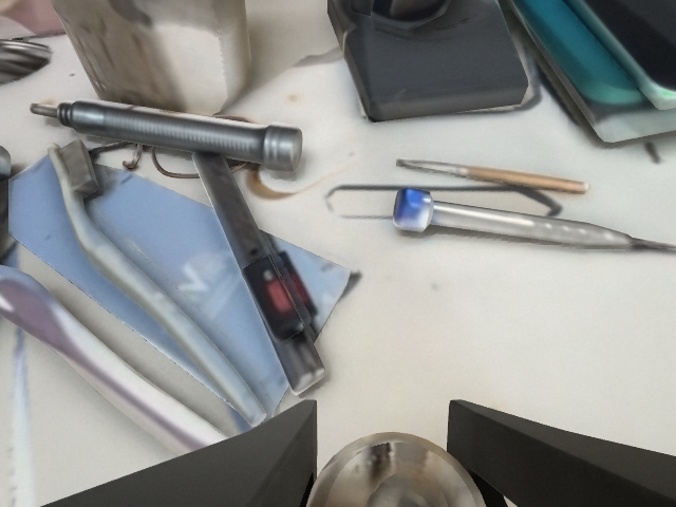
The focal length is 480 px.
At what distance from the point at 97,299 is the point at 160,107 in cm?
9.8

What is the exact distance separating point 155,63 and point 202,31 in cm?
2.5

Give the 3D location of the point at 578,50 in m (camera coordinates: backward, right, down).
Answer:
(-0.229, 0.114, -0.097)

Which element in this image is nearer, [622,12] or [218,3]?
[218,3]

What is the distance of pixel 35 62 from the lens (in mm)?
258

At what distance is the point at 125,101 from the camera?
0.23m

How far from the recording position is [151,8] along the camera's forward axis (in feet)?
0.61

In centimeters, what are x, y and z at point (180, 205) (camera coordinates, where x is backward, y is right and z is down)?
(-20.6, -6.8, -2.1)

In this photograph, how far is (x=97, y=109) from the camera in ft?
0.71

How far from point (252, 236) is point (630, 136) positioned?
18.5cm

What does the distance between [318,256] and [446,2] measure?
14.4 cm

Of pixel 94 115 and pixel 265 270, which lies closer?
pixel 265 270

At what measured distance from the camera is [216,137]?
0.687 ft

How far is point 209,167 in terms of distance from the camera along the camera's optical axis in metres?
0.21

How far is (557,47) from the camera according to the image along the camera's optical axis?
237 mm

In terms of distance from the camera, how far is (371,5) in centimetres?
25.9

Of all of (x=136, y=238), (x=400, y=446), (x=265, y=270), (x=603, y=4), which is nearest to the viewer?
(x=400, y=446)
